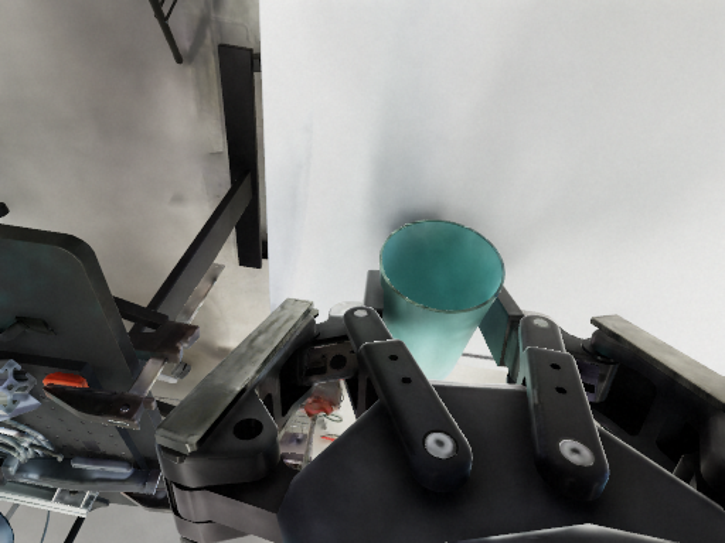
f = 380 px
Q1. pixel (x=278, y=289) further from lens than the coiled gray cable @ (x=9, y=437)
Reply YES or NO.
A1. NO

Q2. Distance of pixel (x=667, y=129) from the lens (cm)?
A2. 13.8 centimeters

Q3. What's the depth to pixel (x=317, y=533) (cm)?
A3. 6.3 centimeters

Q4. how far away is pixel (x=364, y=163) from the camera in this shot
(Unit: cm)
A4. 15.4 centimeters

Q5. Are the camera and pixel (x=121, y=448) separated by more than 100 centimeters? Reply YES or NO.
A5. NO

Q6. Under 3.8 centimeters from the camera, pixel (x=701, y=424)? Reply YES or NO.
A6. NO

